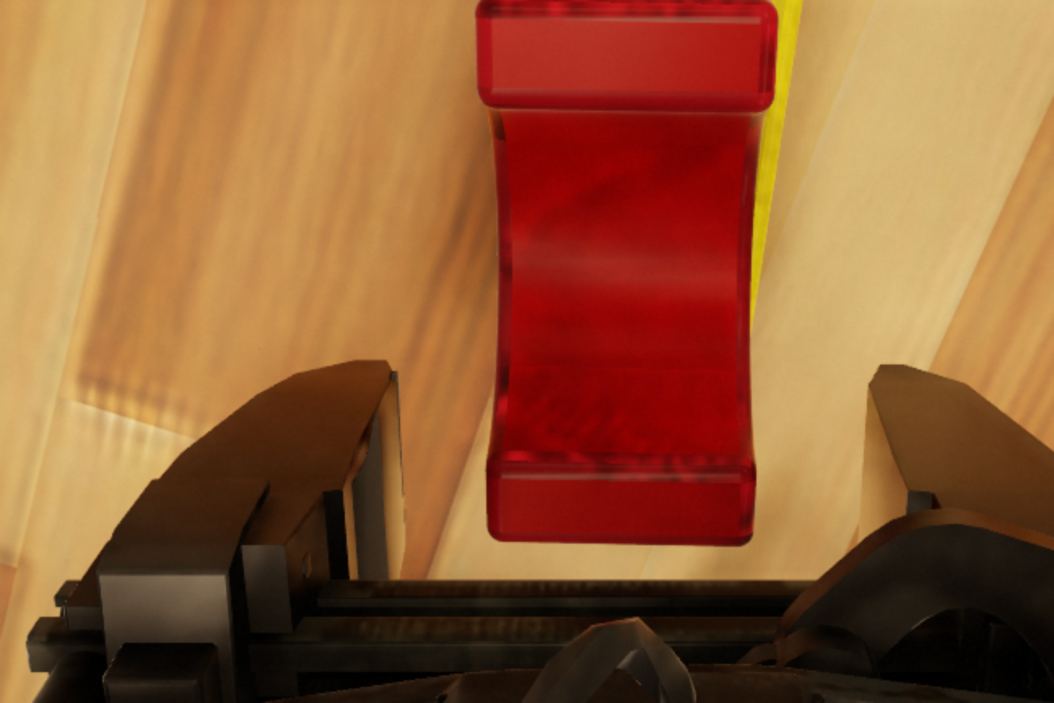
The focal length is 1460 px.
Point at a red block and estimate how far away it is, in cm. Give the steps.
Pixel: (623, 282)
Endpoints: (497, 273), (751, 273)
Apparent span = 751 − 497 = 254 px
Actual span ≈ 2.9 cm
Distance = focal length × actual span ÷ apparent span = 1460 × 2.9 ÷ 254 = 16.7 cm
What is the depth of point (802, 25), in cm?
19.9
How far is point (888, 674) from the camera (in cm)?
12.6
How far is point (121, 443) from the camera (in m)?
0.22
